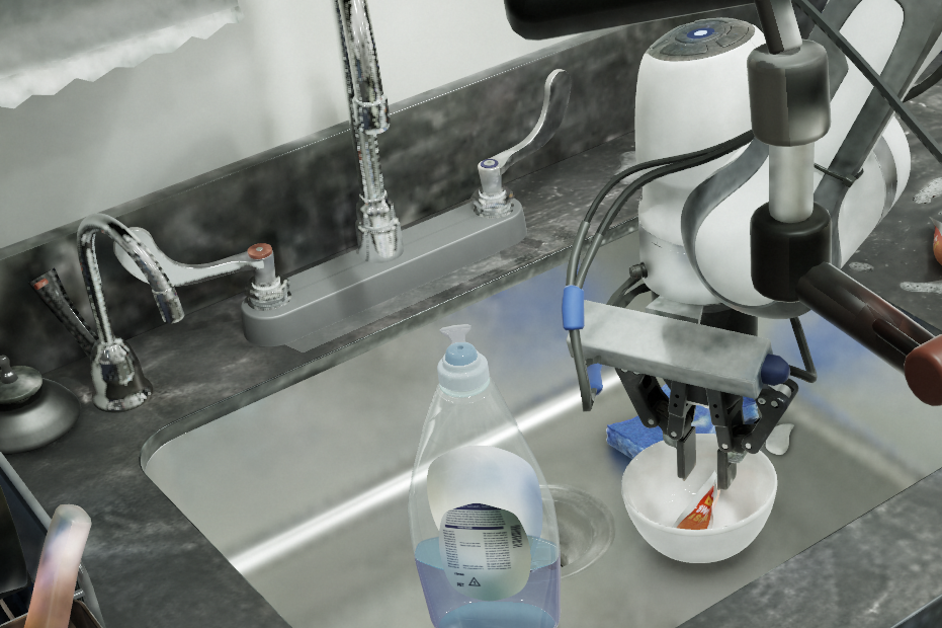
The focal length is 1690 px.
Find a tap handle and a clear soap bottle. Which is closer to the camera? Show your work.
Tap handle: at (554, 106), depth ~ 138.4 cm
Clear soap bottle: at (491, 479), depth ~ 112.8 cm
Compare the depths: 112.8 < 138.4
Closer: clear soap bottle
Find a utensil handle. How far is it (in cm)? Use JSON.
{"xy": [71, 526], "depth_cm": 80.8}
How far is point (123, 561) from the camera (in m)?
1.085
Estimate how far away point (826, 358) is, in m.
1.383
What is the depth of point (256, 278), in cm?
126.0
